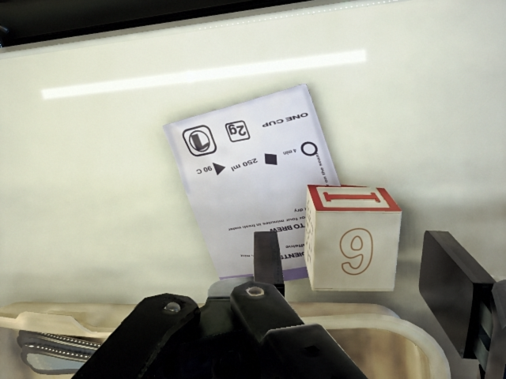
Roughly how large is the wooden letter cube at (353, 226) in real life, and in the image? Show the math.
Actual size ≈ 4.0 cm
Endpoints: (353, 185), (353, 291)
Size in the image = 291 − 185 = 106 px
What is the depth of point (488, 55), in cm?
17.7
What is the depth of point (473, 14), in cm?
17.3
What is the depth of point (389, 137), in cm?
19.5
